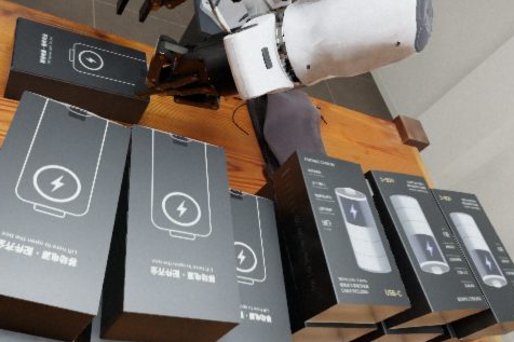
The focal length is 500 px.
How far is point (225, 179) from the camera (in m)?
0.486
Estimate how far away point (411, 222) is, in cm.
59.7
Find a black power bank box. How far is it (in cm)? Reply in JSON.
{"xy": [472, 226], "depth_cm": 66.4}
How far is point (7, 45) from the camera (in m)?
0.693
